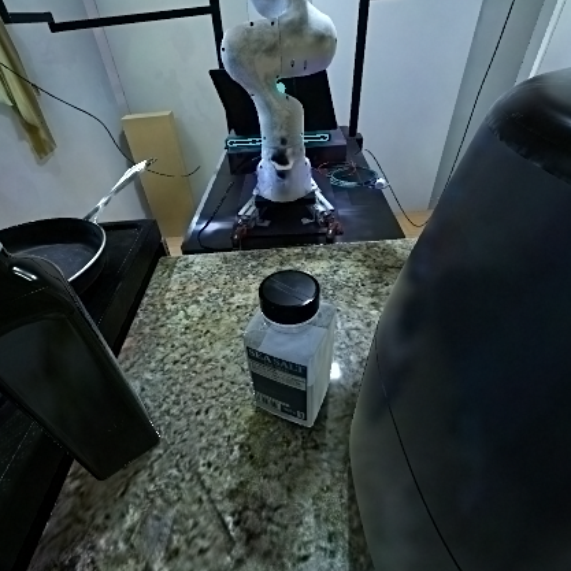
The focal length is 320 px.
Operator: What's the camera depth reading for the small white container at 306,348 in centimetres?
Robot: about 28.1 cm
Operator: Guess how far point 227,292 is from the lens. (Unit: centimetres)
Robot: about 54.4 cm
Operator: How far from the camera would you say point 452,182 is in centimetres?
Robot: about 16.9 cm
